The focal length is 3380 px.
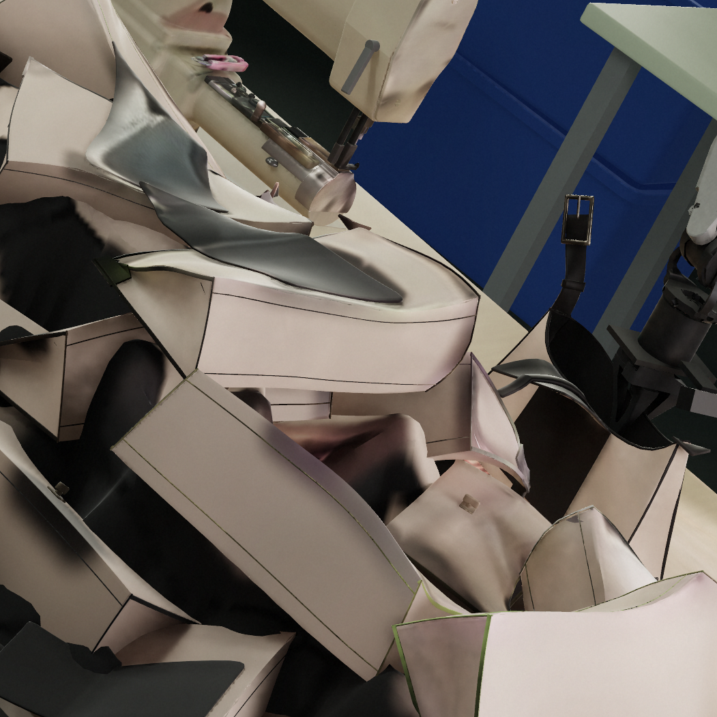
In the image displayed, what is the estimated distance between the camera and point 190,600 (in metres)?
2.731

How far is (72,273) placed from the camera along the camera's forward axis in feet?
9.872

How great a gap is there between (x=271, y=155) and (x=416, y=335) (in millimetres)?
689

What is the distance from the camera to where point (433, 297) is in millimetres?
2888

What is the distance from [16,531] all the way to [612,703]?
49.4 centimetres

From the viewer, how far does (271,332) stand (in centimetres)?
278.3

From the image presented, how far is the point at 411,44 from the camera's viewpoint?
3.394 meters

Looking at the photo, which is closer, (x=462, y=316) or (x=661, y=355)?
(x=462, y=316)

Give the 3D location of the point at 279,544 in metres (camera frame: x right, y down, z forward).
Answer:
(-0.062, 0.146, 2.651)

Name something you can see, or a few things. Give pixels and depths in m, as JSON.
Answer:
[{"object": "beige bag", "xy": [284, 309], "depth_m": 2.776}]

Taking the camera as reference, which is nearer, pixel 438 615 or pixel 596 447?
pixel 438 615

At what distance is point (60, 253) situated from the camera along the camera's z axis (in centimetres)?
300.4

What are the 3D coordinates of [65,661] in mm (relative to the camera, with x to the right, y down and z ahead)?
(-228, 236, 2631)

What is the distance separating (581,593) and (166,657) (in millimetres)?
396

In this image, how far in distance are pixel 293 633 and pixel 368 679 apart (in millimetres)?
107

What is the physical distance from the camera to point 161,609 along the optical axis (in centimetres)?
266.8

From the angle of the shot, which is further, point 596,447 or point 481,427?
point 596,447

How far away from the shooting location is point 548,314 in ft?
11.156
